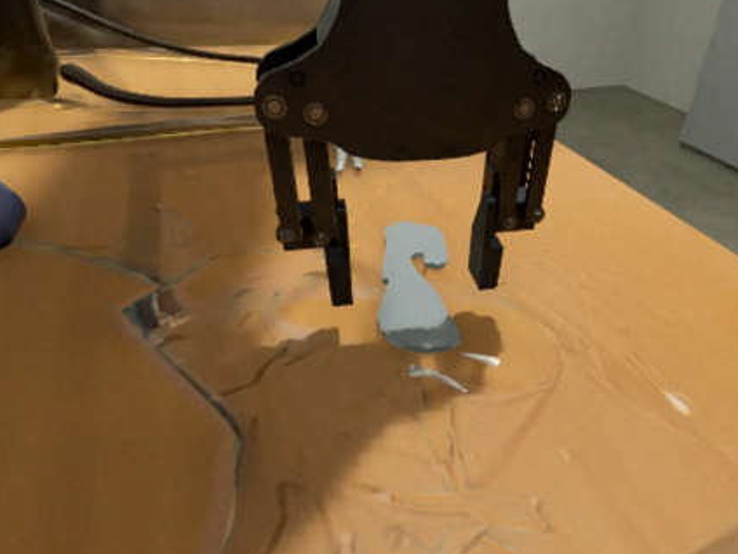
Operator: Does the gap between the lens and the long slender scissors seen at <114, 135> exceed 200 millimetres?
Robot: yes
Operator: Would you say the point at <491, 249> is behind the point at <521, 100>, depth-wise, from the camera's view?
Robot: yes
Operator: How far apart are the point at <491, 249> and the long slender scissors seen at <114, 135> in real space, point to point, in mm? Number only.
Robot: 270
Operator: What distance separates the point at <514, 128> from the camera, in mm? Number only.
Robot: 152
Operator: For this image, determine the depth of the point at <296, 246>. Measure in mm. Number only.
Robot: 178
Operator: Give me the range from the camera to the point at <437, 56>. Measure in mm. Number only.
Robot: 138
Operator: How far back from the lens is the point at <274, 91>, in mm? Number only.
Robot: 140
